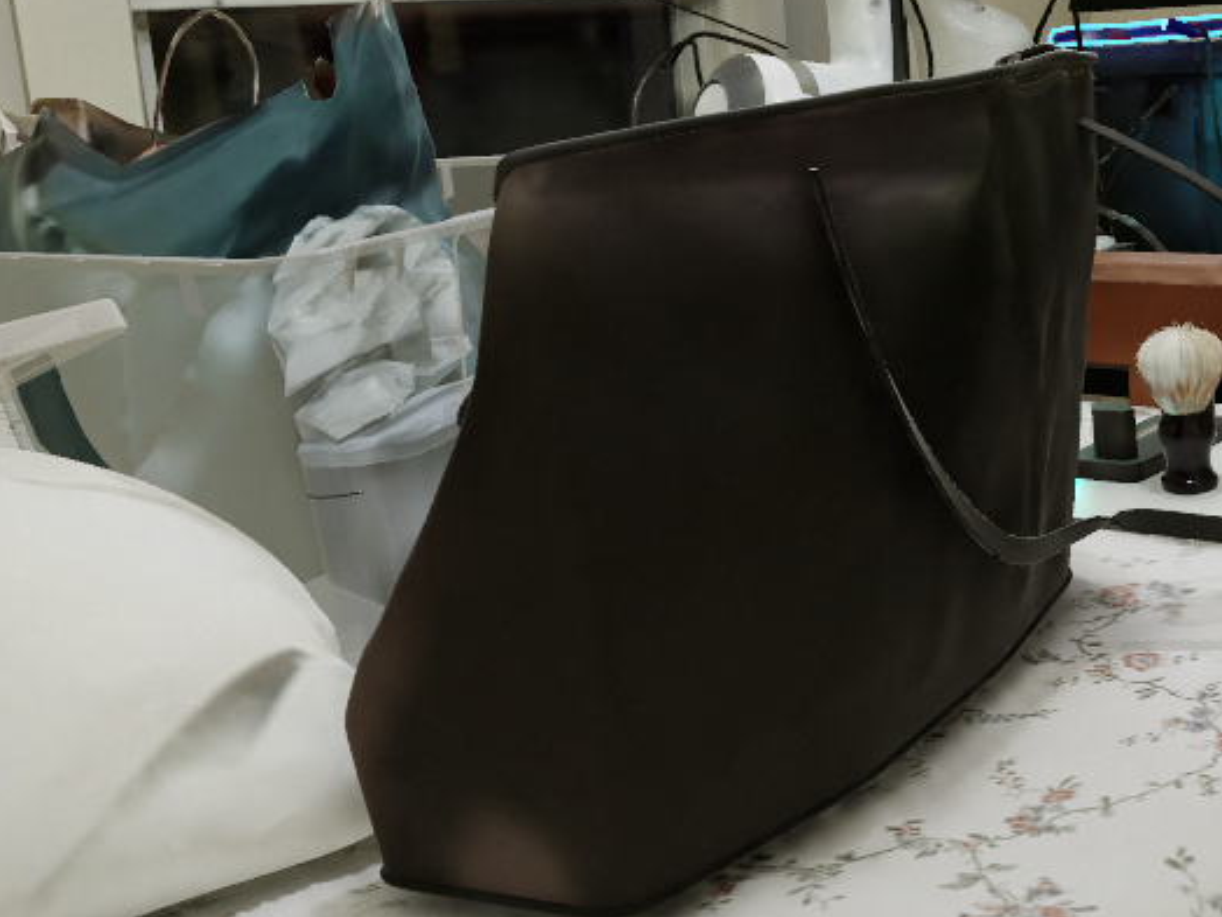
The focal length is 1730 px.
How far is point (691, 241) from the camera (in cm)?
64.7
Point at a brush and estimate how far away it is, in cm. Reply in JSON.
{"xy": [1171, 381], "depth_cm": 108.9}
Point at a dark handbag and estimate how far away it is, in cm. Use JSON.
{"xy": [740, 474], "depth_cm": 66.0}
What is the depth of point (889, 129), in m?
0.719
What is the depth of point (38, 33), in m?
1.862
